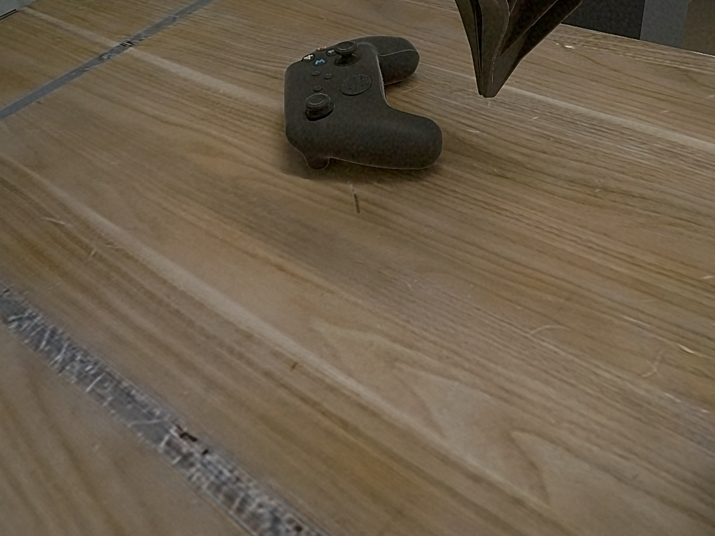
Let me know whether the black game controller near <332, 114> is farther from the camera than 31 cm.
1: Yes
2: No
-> 1
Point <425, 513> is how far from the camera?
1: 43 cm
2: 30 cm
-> 2
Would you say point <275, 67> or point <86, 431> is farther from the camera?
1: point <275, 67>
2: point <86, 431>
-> 1
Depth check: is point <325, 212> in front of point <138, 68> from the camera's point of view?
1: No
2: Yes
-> 2
